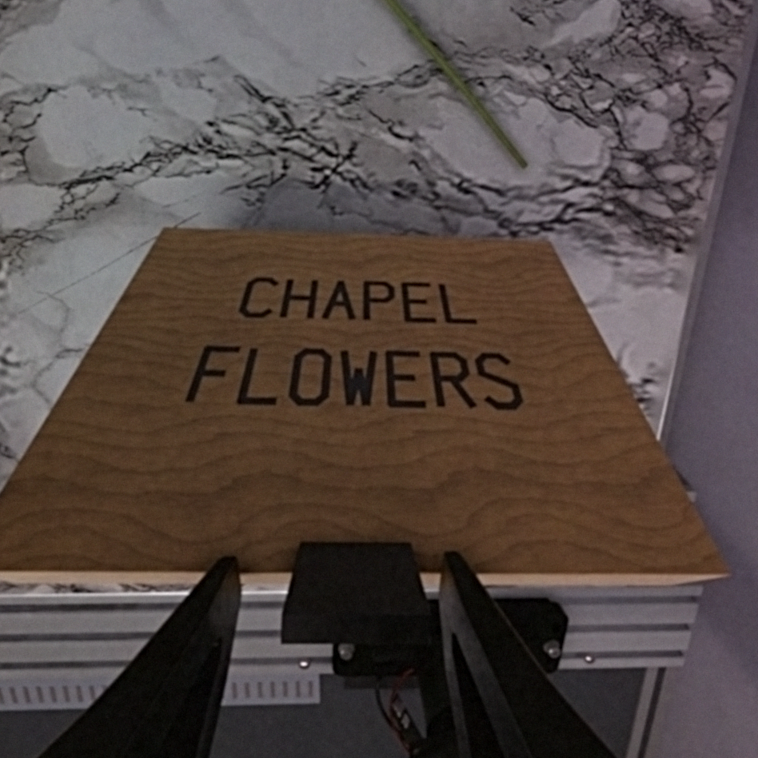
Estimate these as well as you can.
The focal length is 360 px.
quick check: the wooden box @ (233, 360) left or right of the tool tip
left
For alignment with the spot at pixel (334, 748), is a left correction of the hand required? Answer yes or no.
yes
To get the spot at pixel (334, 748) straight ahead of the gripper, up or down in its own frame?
down
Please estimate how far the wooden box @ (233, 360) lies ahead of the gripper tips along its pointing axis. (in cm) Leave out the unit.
6.1
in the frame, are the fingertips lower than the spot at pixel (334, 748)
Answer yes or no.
no
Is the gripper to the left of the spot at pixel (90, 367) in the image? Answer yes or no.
no
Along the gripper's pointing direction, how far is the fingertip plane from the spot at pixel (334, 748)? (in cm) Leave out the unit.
9.9
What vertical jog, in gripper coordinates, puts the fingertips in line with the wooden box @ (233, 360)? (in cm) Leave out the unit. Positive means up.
2.9
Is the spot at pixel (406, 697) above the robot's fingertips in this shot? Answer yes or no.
no
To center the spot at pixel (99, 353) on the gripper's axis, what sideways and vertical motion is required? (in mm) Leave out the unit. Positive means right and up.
-89, 32
